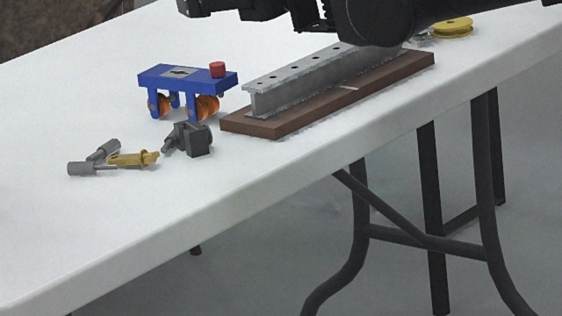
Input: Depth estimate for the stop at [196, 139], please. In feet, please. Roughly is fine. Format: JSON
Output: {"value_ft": 8}
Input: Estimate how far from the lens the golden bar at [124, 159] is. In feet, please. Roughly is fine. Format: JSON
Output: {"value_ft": 8}
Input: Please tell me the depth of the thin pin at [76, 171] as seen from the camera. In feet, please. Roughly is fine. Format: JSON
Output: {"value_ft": 8}
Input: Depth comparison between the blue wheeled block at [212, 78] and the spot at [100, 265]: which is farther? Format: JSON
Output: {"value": "blue wheeled block at [212, 78]"}
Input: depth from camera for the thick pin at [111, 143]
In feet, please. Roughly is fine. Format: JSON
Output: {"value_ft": 8}
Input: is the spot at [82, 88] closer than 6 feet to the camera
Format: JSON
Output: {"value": false}
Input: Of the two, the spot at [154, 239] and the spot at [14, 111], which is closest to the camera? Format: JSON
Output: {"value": "spot at [154, 239]"}
